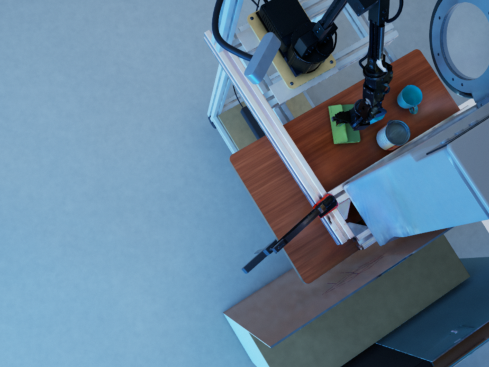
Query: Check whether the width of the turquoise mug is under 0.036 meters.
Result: Nope.
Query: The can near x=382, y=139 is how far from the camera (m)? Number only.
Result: 1.22
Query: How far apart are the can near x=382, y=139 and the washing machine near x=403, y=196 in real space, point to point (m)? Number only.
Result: 0.33
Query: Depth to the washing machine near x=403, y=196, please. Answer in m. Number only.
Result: 0.94
